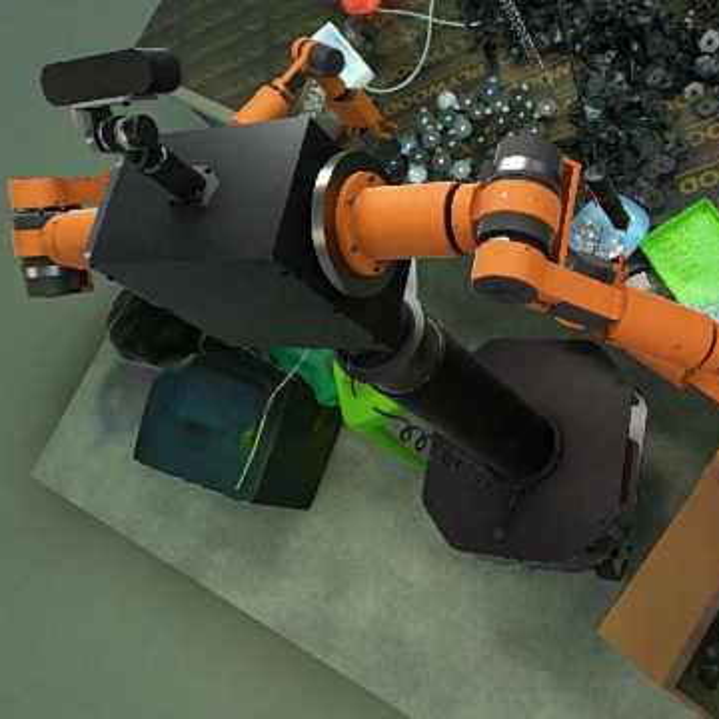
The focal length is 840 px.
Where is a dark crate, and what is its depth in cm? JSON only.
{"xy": [196, 416], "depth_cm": 244.8}
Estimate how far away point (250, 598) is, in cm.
253.6
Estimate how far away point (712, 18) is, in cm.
172.0
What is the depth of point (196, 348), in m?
2.707
